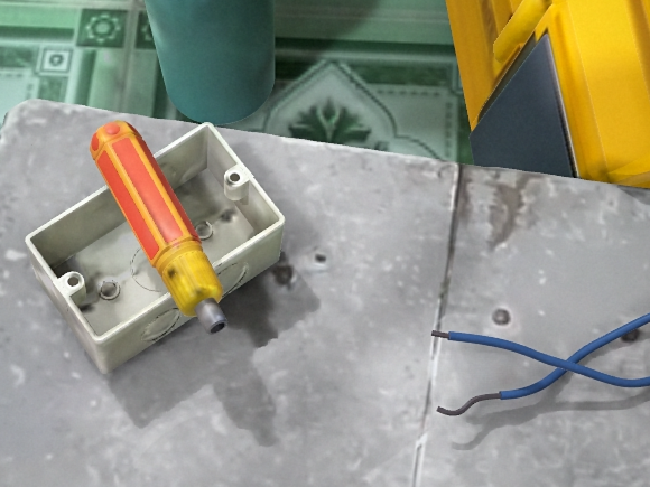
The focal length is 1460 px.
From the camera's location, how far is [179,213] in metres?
0.620

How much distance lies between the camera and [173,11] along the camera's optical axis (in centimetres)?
91.0

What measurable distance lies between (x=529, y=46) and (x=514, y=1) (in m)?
0.042

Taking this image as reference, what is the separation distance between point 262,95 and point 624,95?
0.355 meters

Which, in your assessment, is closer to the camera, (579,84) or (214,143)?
(214,143)

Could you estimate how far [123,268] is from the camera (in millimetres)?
668

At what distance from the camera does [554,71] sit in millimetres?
748

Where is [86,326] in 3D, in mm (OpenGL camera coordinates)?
(-100, -35, -613)

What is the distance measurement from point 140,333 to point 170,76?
0.393m

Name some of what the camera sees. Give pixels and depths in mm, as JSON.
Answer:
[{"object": "blue wires", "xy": [605, 339], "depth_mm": 666}, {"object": "yellow orange screwdriver", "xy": [154, 193], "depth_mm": 621}]

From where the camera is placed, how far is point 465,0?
0.867m

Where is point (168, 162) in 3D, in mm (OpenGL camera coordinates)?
(-71, 37, -665)

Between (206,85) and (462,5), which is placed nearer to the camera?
(462,5)

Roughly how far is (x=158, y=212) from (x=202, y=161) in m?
0.077

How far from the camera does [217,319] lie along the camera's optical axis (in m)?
0.602

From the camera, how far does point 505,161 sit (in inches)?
31.17

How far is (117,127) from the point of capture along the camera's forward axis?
63.5 cm

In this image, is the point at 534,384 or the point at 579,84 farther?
the point at 579,84
